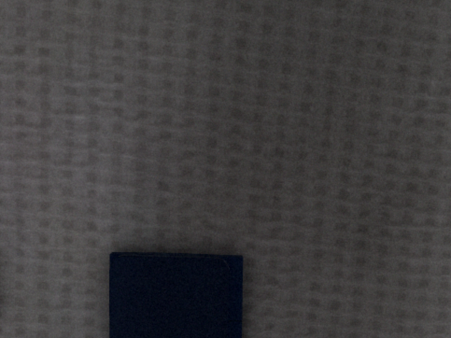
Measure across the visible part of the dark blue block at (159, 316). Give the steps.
Real size ≈ 6.5 cm
Edges: (109, 316), (241, 318)
Size in the image = √((241 - 109)² + (318 - 316)²) = 132 px
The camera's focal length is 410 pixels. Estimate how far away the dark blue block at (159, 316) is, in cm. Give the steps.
Depth = focal length × real size / size in the image = 410 × 6.5 / 132 = 20.2 cm
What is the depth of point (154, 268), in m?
0.20
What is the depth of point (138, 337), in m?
0.20
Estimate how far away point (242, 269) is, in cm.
20.5
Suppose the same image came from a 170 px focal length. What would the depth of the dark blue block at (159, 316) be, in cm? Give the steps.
Depth = focal length × real size / size in the image = 170 × 6.5 / 132 = 8.4 cm
